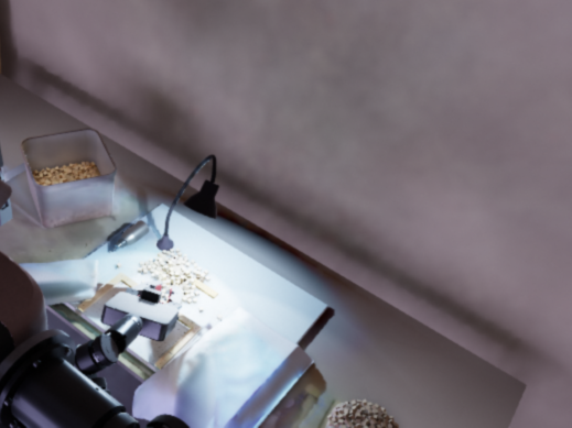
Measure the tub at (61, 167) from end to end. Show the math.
Actual size ≈ 26.9 cm
Opposite edges: (62, 132), (82, 222)
Size in the image = √((82 − 62)² + (222 − 132)²) = 92 px
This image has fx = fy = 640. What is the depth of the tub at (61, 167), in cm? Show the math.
Depth = focal length × actual size / size in the image = 640 × 26.9 / 92 = 187.1 cm
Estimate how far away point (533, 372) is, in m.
1.773
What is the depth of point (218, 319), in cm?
161.1
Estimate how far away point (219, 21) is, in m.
1.798
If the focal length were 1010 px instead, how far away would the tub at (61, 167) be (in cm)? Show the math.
Depth = focal length × actual size / size in the image = 1010 × 26.9 / 92 = 295.3 cm
